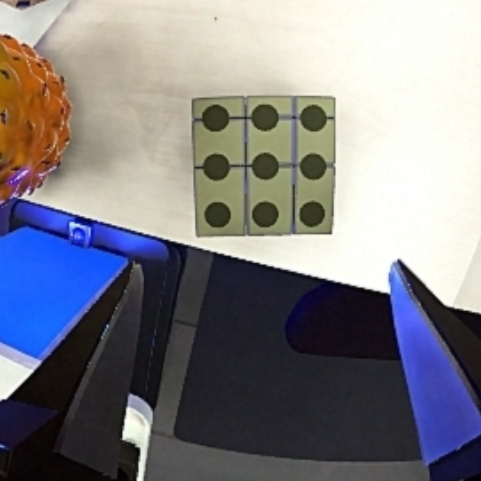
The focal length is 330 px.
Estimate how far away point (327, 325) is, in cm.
52.8
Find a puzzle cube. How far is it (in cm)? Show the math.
Position in the image: (291, 164)
Endpoints: (193, 166), (335, 166)
Size in pixels = 335 - 193 = 142 px
Physical size ≈ 5.7 cm
Distance from the camera = focal length * physical size / size in pixels = 330 * 5.7 / 142 = 13.2 cm
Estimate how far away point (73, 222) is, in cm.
78.8
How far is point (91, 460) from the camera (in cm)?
6.5
